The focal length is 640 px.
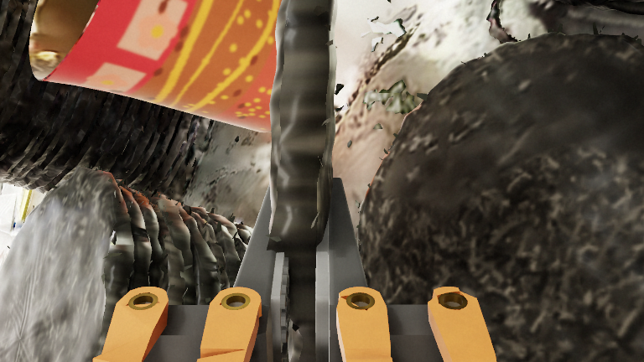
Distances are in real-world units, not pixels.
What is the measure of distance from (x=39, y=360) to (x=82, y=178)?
0.347 feet

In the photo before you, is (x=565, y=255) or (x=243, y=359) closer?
(x=243, y=359)

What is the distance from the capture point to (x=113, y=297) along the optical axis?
308mm

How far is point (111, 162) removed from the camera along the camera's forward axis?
0.601 metres

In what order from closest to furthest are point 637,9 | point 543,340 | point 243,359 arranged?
point 243,359 → point 543,340 → point 637,9

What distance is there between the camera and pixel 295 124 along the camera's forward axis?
153mm

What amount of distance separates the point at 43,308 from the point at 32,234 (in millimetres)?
75

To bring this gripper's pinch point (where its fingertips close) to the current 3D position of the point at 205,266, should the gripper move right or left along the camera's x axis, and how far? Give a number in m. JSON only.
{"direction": "left", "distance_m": 0.060}

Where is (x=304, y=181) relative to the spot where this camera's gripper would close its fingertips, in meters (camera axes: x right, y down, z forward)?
(0.001, -0.010, -0.048)

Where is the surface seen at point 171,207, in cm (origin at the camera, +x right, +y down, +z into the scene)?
(-9.0, 1.6, 38.6)

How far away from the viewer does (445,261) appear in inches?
14.24

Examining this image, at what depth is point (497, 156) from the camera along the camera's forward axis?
1.172 ft

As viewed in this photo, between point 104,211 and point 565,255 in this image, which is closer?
point 565,255

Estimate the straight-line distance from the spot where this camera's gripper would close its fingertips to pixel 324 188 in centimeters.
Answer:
3.2

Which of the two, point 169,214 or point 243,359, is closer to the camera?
point 243,359

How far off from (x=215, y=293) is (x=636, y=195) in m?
0.218

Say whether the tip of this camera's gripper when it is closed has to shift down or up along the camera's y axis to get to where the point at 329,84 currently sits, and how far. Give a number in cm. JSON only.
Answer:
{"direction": "up", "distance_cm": 3.4}

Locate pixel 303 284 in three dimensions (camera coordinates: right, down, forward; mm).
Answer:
(-5, 27, 165)

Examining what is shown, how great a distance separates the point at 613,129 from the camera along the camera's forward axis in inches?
12.34

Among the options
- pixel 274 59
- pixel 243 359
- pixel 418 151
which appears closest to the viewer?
pixel 243 359

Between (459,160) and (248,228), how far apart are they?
0.494 feet

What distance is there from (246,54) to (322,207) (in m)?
0.332

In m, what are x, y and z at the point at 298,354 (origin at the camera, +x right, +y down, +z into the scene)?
(-0.007, 0.048, 0.179)

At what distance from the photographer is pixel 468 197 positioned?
0.364m

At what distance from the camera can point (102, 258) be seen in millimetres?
326

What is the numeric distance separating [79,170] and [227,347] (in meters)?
0.307

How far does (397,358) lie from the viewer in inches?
5.20
